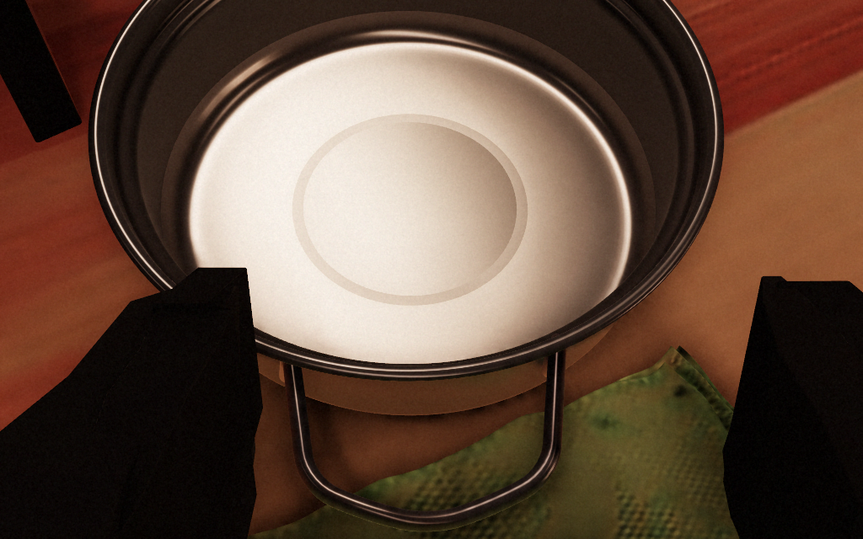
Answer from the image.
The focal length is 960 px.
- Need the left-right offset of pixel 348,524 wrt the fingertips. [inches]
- Left 0.7 inches
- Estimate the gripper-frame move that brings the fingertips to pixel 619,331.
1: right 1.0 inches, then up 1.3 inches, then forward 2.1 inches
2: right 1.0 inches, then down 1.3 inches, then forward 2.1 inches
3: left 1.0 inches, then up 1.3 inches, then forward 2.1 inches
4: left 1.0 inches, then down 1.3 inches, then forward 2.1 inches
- 2: right 1.0 inches, then down 1.3 inches, then forward 2.1 inches
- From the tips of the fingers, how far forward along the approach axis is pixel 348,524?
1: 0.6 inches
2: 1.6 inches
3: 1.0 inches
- 1: 0.6 inches
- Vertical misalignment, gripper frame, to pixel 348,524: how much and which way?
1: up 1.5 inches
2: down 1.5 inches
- 2: down 1.5 inches
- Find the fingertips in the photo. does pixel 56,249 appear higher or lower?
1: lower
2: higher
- 2: higher
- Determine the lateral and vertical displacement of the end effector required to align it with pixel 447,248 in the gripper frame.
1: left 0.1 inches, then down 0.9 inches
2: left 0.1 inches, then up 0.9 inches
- 1: left 0.1 inches, then down 0.9 inches
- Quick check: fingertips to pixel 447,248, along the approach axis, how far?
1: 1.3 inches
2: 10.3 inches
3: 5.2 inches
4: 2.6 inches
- 4: 2.6 inches
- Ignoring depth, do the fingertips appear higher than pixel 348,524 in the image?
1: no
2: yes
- 2: yes
